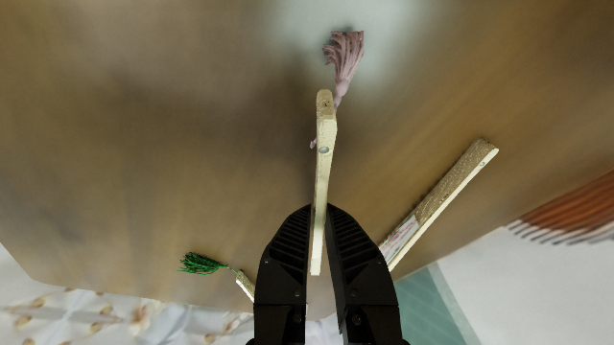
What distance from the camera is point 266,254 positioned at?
4.18 inches

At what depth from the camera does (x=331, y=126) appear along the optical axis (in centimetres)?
7.6

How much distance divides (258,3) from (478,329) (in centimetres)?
42.5

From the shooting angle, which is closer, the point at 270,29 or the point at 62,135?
the point at 270,29

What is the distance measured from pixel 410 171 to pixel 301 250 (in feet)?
0.51

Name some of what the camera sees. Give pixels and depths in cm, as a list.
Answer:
- green folding fan (241, 280): 34.9 cm
- white folding fan (325, 148): 8.4 cm

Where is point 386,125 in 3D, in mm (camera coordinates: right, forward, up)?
(67, 177, 40)

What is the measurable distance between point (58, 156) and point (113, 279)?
30.5 centimetres

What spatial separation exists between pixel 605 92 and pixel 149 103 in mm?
350

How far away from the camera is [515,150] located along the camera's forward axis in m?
0.20

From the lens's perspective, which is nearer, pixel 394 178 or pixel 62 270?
pixel 394 178

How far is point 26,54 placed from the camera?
14.2cm

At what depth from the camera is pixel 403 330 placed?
0.36 m

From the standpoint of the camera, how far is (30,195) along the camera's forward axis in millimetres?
235

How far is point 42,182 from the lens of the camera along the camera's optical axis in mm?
221

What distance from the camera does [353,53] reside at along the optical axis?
4.17 inches

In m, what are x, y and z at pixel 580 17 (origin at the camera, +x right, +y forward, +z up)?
(0.168, 0.129, 0.095)

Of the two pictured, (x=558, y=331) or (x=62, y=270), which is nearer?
(x=558, y=331)
